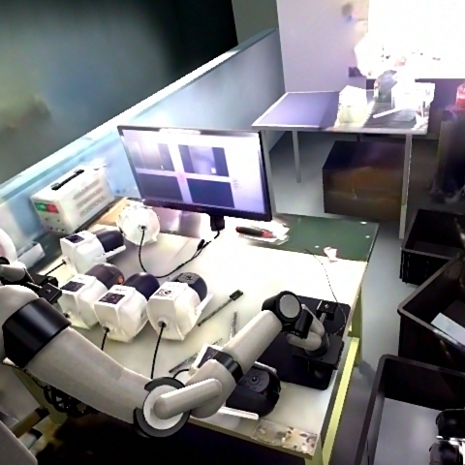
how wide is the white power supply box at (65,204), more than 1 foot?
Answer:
nope
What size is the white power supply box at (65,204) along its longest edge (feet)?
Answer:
1.0
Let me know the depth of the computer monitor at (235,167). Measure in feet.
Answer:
4.4
